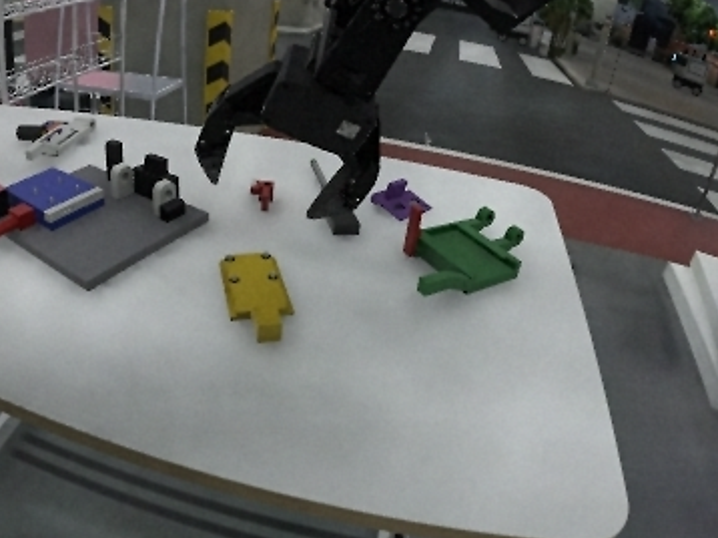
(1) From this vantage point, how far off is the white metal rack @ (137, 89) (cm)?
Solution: 215.8
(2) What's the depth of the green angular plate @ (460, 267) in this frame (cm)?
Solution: 53.0
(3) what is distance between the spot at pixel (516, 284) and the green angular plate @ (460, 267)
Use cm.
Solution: 7.5
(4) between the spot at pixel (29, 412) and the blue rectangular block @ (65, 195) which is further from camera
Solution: blue rectangular block @ (65, 195)
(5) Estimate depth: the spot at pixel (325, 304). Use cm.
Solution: 49.1
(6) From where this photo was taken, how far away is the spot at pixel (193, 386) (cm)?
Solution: 38.5
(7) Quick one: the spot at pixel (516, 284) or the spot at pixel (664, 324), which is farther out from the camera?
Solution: spot at pixel (664, 324)
